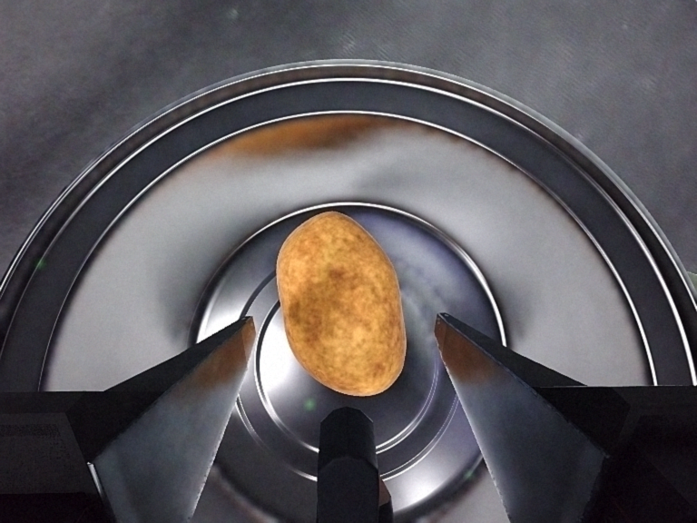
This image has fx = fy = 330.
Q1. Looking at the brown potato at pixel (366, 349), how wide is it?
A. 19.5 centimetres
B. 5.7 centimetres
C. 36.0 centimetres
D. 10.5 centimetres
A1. B

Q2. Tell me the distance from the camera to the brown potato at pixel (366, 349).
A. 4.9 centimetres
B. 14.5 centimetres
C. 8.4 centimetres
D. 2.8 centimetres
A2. B

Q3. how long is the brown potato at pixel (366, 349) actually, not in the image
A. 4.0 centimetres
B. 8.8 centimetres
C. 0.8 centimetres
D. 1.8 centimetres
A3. B

